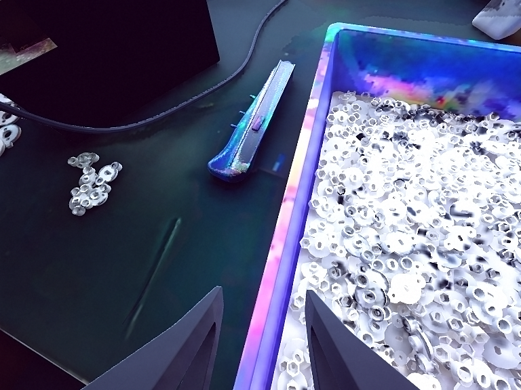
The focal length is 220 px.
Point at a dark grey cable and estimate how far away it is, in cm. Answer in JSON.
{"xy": [106, 131], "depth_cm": 17.2}
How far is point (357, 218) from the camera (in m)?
0.164
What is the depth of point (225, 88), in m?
0.255
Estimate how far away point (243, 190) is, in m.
0.209
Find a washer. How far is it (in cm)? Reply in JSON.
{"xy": [7, 128], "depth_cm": 24.5}
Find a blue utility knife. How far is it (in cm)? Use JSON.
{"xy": [247, 130], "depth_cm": 21.2}
